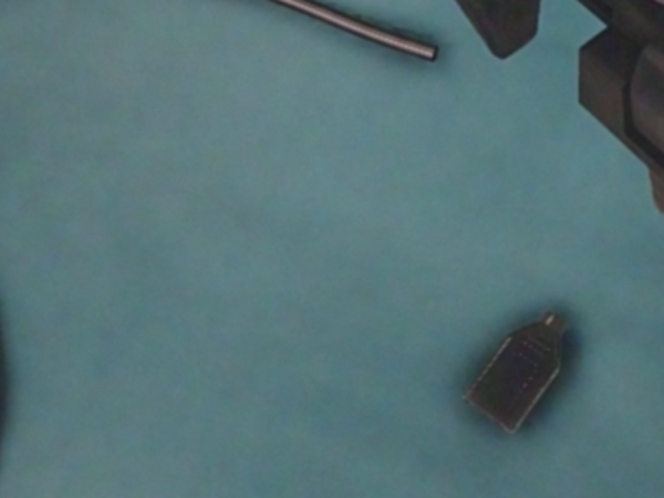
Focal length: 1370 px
The spot at (88, 86) sits 17.4 inches from the camera.
The range from the camera to the spot at (456, 185) is 16.3 inches.
The camera's distance to the spot at (331, 46) comes out to 17.0 inches.
The picture puts the spot at (426, 27) at a depth of 16.8 inches.
In camera coordinates, the spot at (197, 14) has a depth of 17.3 inches.
Measured from the camera, the spot at (555, 404) is 15.6 inches away.
The camera is separated from the spot at (228, 193) by 16.8 inches.
